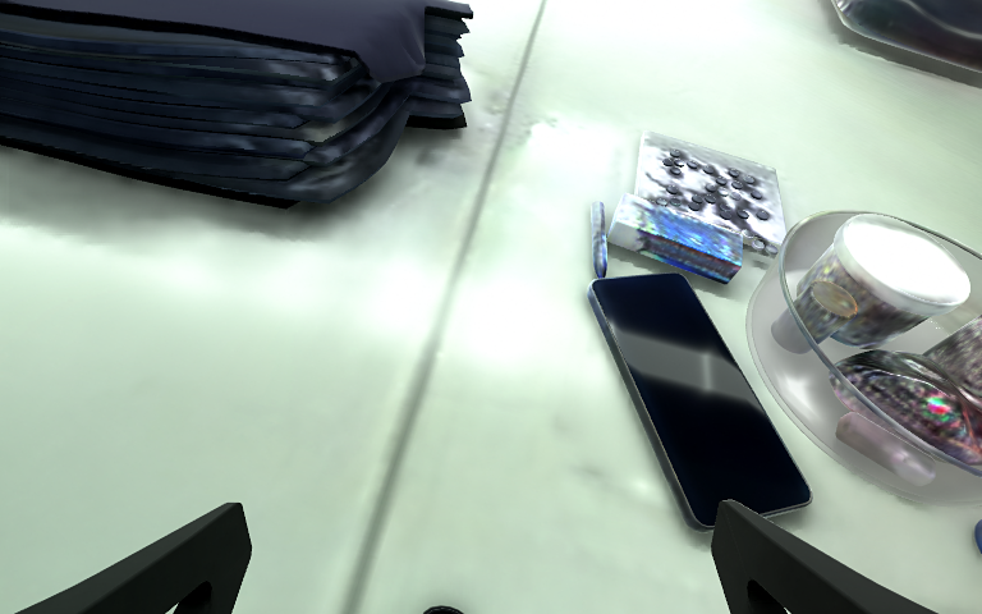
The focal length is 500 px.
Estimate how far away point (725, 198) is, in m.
0.414
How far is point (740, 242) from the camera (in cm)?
36.5
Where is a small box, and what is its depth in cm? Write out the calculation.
Pixel: (679, 239)
Edges: (614, 215), (741, 262)
Apparent span = √((741 − 614)² + (262 − 215)²) = 135 px
Physical span ≈ 9.4 cm
Distance = focal length × physical span / apparent span = 500 × 9.4 / 135 = 34.8 cm
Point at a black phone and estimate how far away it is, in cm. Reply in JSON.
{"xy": [742, 444], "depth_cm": 27.8}
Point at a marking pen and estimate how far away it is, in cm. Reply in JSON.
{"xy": [600, 214], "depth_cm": 37.7}
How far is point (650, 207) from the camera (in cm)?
37.2
